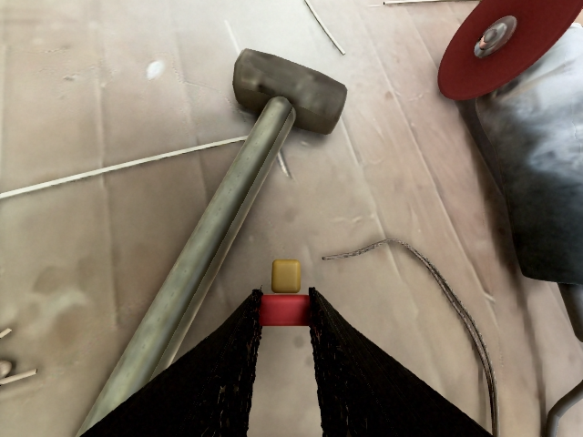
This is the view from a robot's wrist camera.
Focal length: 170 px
> How far is the spot at x=220, y=401 located from the grey cord at x=558, y=407?
(1) 0.080 meters (2) 0.121 meters (3) 0.183 meters (4) 0.277 meters
4
> How far is the spot at x=239, y=313 located from the white strip at x=99, y=171?
(1) 0.710 meters (2) 1.412 meters (3) 0.356 meters (4) 0.179 meters
4
> How far is the thin dark twisted wire at x=437, y=279 located from the spot at x=453, y=163?
(1) 0.083 meters (2) 0.206 meters (3) 0.131 meters
3
> How far is the spot at x=545, y=42 located from the sledgehammer at x=302, y=86?
(1) 0.199 meters (2) 0.415 meters
1
> How far is the spot at x=379, y=153 located from the spot at x=421, y=152?
(1) 0.050 meters (2) 0.496 meters (3) 0.108 meters (4) 0.231 meters
1
> Which of the two, the spot at x=421, y=152 or the thin dark twisted wire at x=437, y=279, is further from the camera?
(1) the thin dark twisted wire at x=437, y=279 (2) the spot at x=421, y=152
2
> Judging by depth only, is the white strip at x=99, y=171 nearer to the viewer than the spot at x=453, y=163?
(1) Yes (2) No
1
